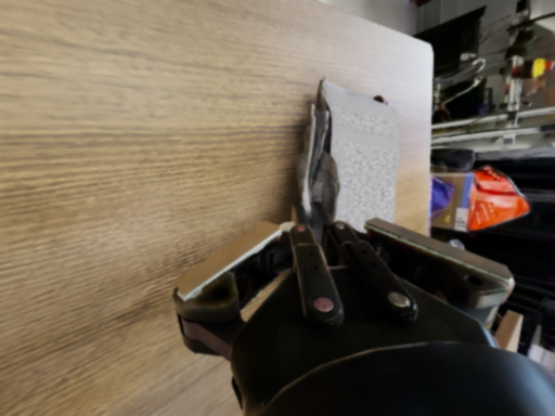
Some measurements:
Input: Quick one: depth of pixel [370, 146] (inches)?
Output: 9.9 inches
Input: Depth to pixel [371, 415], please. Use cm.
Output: 3.5 centimeters
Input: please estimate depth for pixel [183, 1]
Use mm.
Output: 151 millimeters
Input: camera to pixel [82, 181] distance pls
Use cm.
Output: 13.2 centimeters
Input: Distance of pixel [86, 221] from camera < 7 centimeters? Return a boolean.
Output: False
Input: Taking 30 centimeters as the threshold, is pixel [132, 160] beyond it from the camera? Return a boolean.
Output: False
